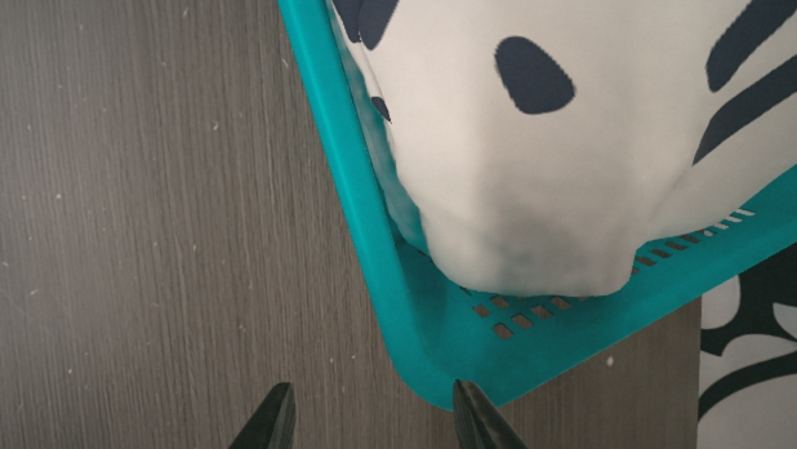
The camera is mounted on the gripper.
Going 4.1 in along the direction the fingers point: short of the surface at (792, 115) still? no
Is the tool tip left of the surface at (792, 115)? yes
